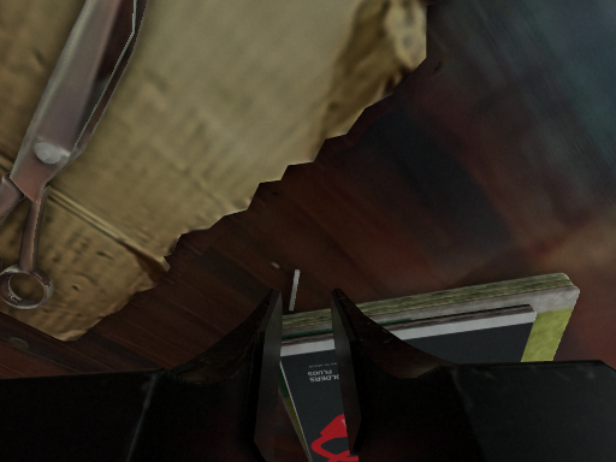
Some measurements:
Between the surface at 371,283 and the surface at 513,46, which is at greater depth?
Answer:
The surface at 371,283
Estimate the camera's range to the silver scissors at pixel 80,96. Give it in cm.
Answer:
10.3 centimetres
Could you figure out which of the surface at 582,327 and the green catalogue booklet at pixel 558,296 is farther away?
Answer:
The surface at 582,327
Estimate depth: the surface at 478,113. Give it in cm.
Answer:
12.0 centimetres
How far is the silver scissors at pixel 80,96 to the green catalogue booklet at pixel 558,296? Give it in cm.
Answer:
22.9 centimetres
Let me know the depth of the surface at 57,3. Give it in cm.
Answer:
9.5 centimetres
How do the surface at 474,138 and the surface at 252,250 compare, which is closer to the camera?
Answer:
The surface at 474,138
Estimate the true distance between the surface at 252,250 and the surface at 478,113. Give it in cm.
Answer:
11.5 centimetres
